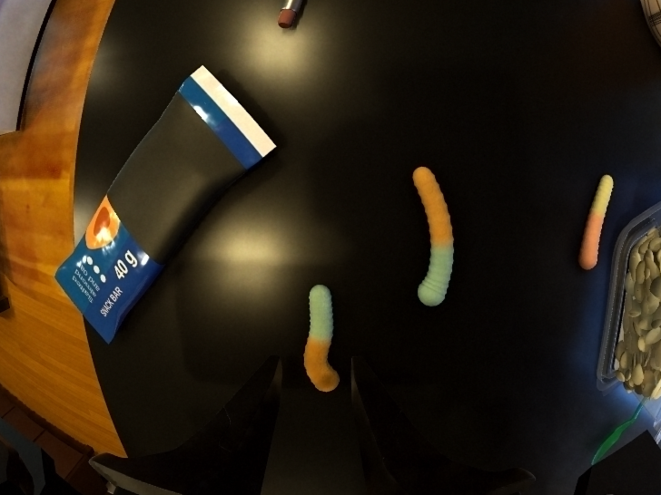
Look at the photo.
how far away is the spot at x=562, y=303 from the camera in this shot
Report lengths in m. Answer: About 0.124 metres from the camera.
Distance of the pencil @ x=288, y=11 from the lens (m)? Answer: The camera is 0.092 metres from the pencil @ x=288, y=11.
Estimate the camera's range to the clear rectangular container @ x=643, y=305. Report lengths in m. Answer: The camera is 0.094 metres from the clear rectangular container @ x=643, y=305.
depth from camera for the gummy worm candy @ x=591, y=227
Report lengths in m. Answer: It's 0.108 metres away.
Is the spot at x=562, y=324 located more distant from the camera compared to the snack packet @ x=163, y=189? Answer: yes
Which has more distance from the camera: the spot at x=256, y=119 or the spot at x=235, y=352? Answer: Looks like the spot at x=235, y=352.
